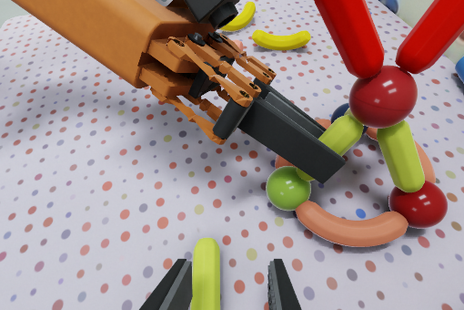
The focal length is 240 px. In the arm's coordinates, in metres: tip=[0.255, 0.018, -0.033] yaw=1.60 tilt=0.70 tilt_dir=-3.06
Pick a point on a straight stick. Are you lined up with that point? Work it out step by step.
Straight stick: pixel (404, 153)
Spot straight below the gripper: (238, 291)
Gap right in the image ≈ 0.103 m
Gap up in the image ≈ 0.064 m
Image right, in the arm's axes = (cos(yaw), sin(yaw)) = (cos(1.60), sin(1.60)) = (-0.029, 1.000)
Image up, in the arm's axes = (-sin(yaw), cos(yaw)) = (-1.000, -0.029)
Move = gap right × image right + gap up × image up = 0.103 × (-0.029, 1.000) + 0.064 × (-1.000, -0.029) = (-0.067, 0.101) m
New position = tip + move = (0.255, 0.018) + (-0.067, 0.101) = (0.188, 0.119) m
Distance to move = √((-0.067)² + 0.101²) = 0.121 m
Lined up (within 0.02 m)? 0.121 ≥ 0.02, so no
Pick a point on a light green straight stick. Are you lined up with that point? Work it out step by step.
Light green straight stick: pixel (204, 256)
Spot straight below the gripper: (238, 291)
Gap right in the image ≈ -0.022 m
Gap up in the image ≈ 0.018 m
Image right, in the arm's axes = (cos(yaw), sin(yaw)) = (cos(1.60), sin(1.60)) = (-0.029, 1.000)
Image up, in the arm's axes = (-sin(yaw), cos(yaw)) = (-1.000, -0.029)
Move = gap right × image right + gap up × image up = -0.022 × (-0.029, 1.000) + 0.018 × (-1.000, -0.029) = (-0.017, -0.023) m
New position = tip + move = (0.255, 0.018) + (-0.017, -0.023) = (0.238, -0.005) m
Distance to move = √((-0.017)² + (-0.023)²) = 0.029 m
Lined up (within 0.02 m)? 0.029 ≥ 0.02, so no
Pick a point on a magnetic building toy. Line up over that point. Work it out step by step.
Magnetic building toy: pixel (397, 94)
Spot straight below the gripper: (238, 291)
Gap right in the image ≈ 0.086 m
Gap up in the image ≈ 0.076 m
Image right, in the arm's axes = (cos(yaw), sin(yaw)) = (cos(1.60), sin(1.60)) = (-0.029, 1.000)
Image up, in the arm's axes = (-sin(yaw), cos(yaw)) = (-1.000, -0.029)
Move = gap right × image right + gap up × image up = 0.086 × (-0.029, 1.000) + 0.076 × (-1.000, -0.029) = (-0.078, 0.084) m
New position = tip + move = (0.255, 0.018) + (-0.078, 0.084) = (0.177, 0.102) m
Distance to move = √((-0.078)² + 0.084²) = 0.115 m
Lined up to begin with (within 0.02 m)? 0.115 ≥ 0.02, so no
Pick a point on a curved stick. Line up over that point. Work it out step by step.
Curved stick: pixel (374, 233)
Spot straight below the gripper: (238, 291)
Gap right in the image ≈ 0.091 m
Gap up in the image ≈ 0.030 m
Image right, in the arm's axes = (cos(yaw), sin(yaw)) = (cos(1.60), sin(1.60)) = (-0.029, 1.000)
Image up, in the arm's axes = (-sin(yaw), cos(yaw)) = (-1.000, -0.029)
Move = gap right × image right + gap up × image up = 0.091 × (-0.029, 1.000) + 0.030 × (-1.000, -0.029) = (-0.033, 0.090) m
New position = tip + move = (0.255, 0.018) + (-0.033, 0.090) = (0.222, 0.108) m
Distance to move = √((-0.033)² + 0.090²) = 0.096 m
Lined up to begin with (within 0.02 m)? 0.096 ≥ 0.02, so no
